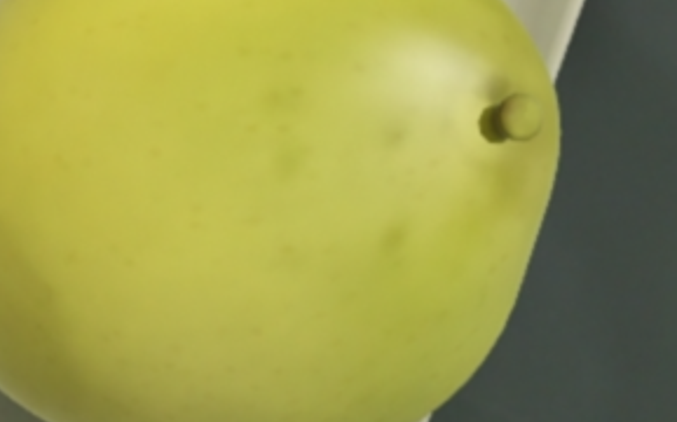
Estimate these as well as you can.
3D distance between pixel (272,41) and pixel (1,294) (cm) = 4.2
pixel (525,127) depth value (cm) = 15.5
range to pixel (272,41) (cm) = 15.6
